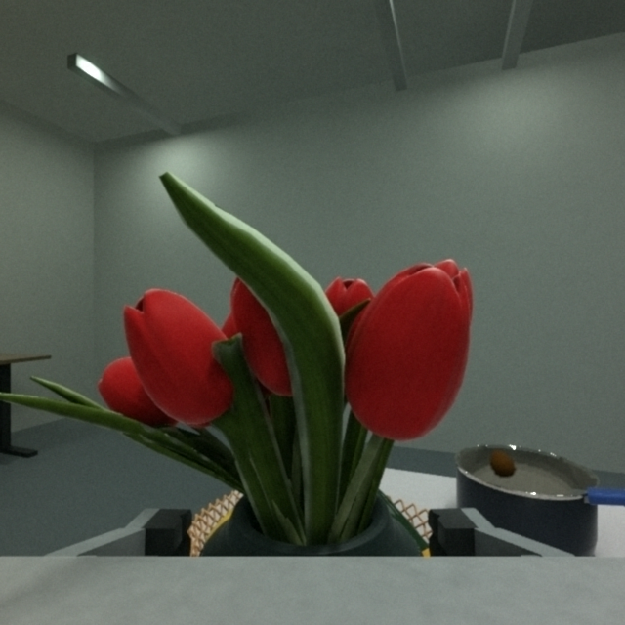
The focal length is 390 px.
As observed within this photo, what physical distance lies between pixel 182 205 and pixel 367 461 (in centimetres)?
8.9

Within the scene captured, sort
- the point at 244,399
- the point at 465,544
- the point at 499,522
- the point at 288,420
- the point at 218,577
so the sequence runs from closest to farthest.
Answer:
the point at 218,577 < the point at 465,544 < the point at 244,399 < the point at 288,420 < the point at 499,522

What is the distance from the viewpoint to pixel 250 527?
5.65 inches

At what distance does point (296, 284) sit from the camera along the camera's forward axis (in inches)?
3.90

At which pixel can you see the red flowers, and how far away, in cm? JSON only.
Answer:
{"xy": [198, 368], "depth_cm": 12.4}

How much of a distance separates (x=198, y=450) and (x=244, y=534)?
4.9 cm

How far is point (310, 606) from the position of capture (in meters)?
0.064

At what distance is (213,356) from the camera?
0.127 meters

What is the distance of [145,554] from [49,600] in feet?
0.162

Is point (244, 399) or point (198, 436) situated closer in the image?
point (244, 399)

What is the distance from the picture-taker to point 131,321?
123 millimetres

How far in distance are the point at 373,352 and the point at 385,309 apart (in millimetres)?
12

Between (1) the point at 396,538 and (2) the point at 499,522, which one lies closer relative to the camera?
(1) the point at 396,538

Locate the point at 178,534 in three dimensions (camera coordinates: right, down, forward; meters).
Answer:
(-0.040, 0.066, 0.115)

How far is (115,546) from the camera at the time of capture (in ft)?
0.338

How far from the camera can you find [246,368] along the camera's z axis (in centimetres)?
13.2

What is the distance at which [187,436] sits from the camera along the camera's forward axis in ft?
0.595

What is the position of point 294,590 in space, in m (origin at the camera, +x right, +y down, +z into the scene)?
(-0.003, 0.049, 0.068)
